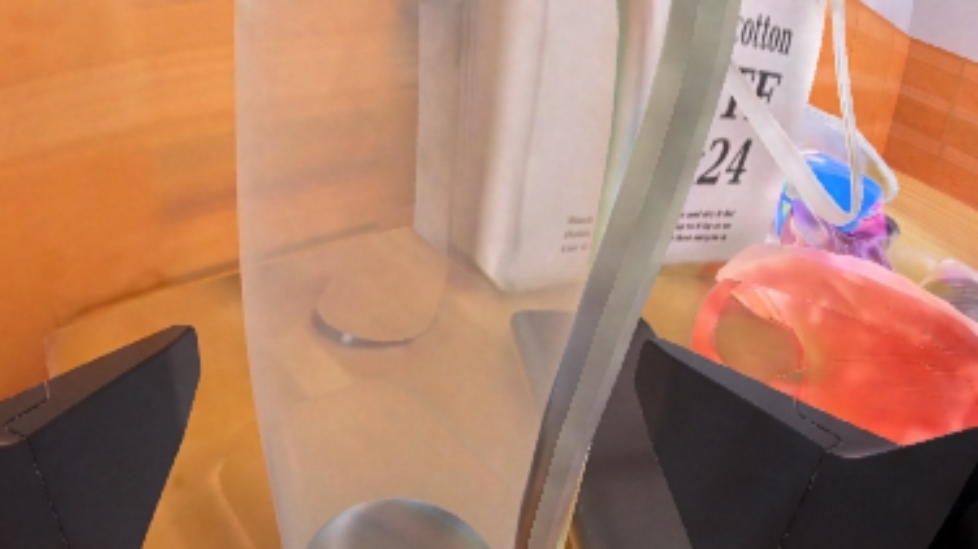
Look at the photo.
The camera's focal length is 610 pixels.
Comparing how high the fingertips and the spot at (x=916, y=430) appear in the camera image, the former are higher.
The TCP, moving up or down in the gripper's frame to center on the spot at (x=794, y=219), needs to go 1.8 cm down.
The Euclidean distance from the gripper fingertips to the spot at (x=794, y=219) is 29.4 cm.
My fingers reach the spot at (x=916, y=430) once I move 19.0 cm right, 5.4 cm down and 3.5 cm forward.
